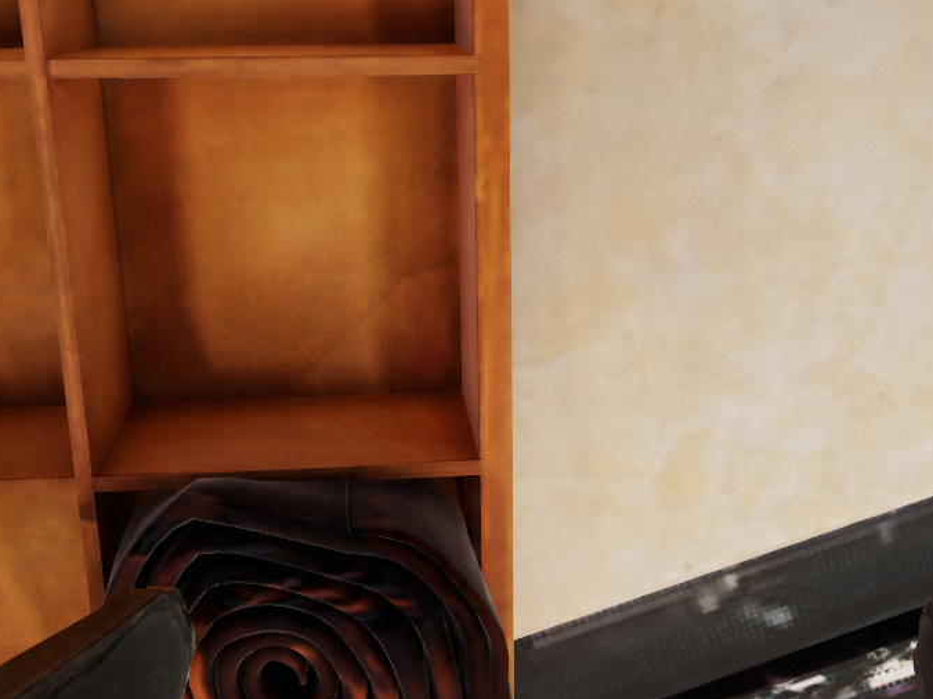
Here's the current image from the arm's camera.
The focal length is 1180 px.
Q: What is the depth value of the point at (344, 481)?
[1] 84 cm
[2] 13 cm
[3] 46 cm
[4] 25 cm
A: 4
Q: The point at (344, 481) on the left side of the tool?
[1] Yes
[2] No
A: 1
